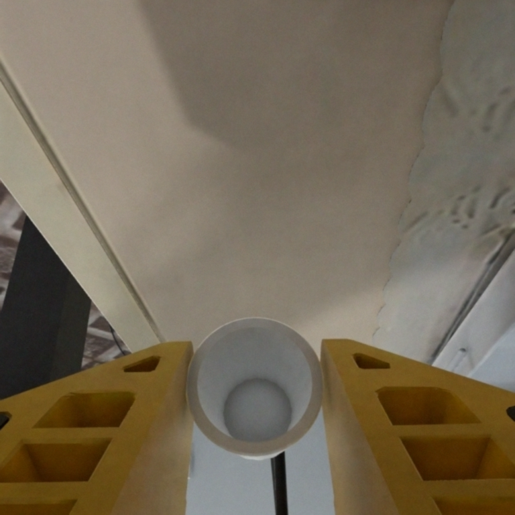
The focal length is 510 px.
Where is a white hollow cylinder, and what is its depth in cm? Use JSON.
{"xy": [276, 382], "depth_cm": 11.9}
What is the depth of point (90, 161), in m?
0.11
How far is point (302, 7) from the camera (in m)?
0.08
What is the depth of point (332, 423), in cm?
8.9
